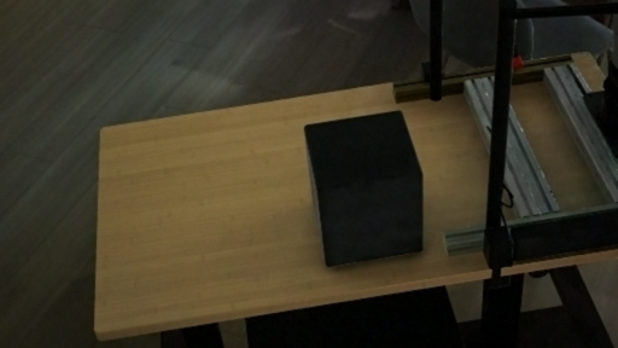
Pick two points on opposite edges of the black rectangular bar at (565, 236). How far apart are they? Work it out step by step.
Physical span ~ 6.6 cm
Endpoints: (562, 218), (568, 252)
Span in pixels = sqrt((568 - 562)**2 + (252 - 218)**2) = 35 px
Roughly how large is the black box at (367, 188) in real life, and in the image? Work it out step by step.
Physical span ~ 26.9 cm
Endpoints: (356, 117), (379, 258)
Span in pixels = sqrt((379 - 356)**2 + (258 - 117)**2) = 143 px
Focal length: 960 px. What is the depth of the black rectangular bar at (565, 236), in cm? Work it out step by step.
Distance from the camera = focal length * physical span / span in pixels = 960 * 6.6 / 35 = 181.0 cm
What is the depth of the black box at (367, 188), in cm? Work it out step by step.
Distance from the camera = focal length * physical span / span in pixels = 960 * 26.9 / 143 = 180.6 cm
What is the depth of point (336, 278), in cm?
179.8
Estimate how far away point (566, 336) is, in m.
2.409
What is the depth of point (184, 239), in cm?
190.5
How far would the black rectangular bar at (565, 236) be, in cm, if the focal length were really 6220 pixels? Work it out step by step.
Distance from the camera = focal length * physical span / span in pixels = 6220 * 6.6 / 35 = 1172.9 cm
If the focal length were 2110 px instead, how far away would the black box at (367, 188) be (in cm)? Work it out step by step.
Distance from the camera = focal length * physical span / span in pixels = 2110 * 26.9 / 143 = 396.9 cm
